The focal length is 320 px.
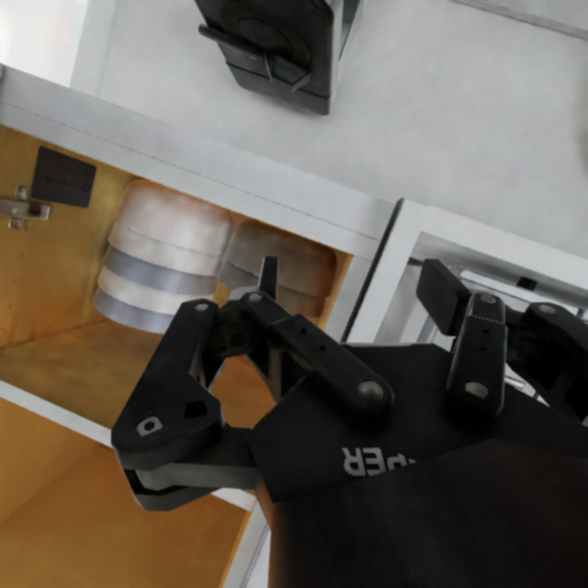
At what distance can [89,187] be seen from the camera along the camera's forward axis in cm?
42.8

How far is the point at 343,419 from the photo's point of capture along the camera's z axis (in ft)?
0.248

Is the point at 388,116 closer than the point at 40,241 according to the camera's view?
No

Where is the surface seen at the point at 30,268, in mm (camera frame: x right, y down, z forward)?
(-319, -31, 389)

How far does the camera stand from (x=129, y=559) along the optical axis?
0.520 meters

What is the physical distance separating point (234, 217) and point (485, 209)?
1.484ft

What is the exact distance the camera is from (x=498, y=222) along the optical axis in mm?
565

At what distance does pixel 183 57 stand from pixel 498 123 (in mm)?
579

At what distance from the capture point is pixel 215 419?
0.073 m

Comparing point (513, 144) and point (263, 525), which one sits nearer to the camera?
point (263, 525)

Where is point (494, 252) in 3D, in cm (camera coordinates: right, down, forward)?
(14.2, -3.0, 22.7)

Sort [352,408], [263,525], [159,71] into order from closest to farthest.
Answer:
[352,408], [263,525], [159,71]

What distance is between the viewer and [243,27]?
15.08 inches

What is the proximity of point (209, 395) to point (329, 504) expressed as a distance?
0.041 meters

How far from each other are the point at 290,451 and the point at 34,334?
503 millimetres

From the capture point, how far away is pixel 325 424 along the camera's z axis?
75mm

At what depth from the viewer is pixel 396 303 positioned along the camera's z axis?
42.1 centimetres
